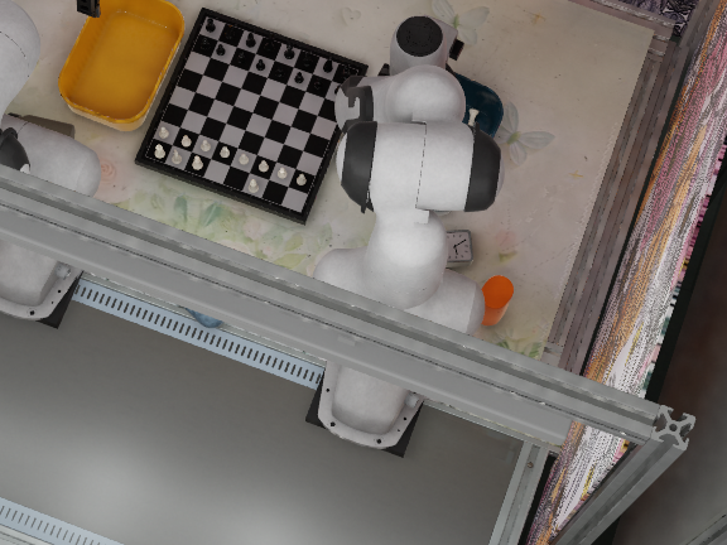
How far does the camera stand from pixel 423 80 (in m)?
2.357

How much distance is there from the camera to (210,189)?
3.028 meters

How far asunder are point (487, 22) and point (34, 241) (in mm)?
1367

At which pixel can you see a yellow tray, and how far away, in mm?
(106, 51), 3106 mm

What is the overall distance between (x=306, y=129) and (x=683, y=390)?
79.1 centimetres

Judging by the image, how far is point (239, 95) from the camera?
307.8 cm

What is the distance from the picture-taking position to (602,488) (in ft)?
7.166

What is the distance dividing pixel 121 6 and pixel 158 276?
1.237 metres

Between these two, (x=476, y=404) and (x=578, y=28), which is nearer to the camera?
(x=476, y=404)

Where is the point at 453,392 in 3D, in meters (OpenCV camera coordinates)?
(0.100, 0.133, 1.974)

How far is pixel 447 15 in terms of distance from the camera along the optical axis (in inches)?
124.66

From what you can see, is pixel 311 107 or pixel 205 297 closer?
pixel 205 297

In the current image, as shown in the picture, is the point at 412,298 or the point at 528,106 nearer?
the point at 412,298

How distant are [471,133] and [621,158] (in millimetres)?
849

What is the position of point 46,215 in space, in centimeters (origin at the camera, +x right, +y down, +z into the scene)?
(-35.0, -6.3, 195.5)

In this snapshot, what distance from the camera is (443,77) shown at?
2.365 meters

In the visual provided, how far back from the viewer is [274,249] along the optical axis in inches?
118.47

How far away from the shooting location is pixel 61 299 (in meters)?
2.932
